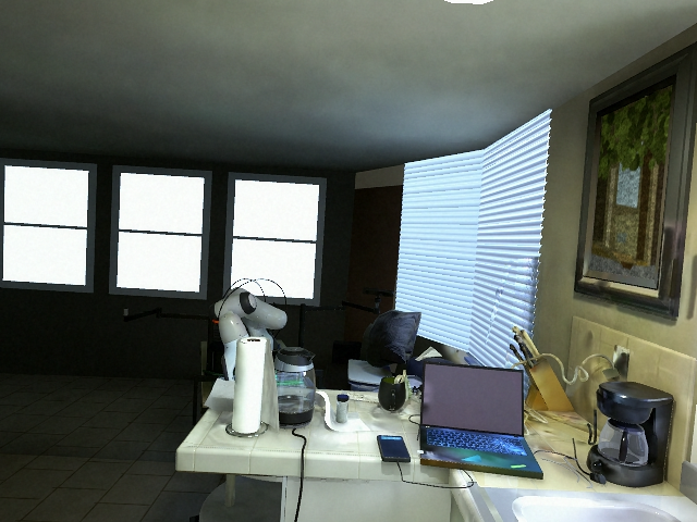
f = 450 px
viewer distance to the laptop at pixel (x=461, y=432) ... 4.8 ft.
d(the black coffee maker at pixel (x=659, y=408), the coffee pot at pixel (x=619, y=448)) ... 0.5 ft.
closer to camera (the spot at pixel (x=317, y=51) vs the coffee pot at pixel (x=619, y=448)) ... The coffee pot at pixel (x=619, y=448).
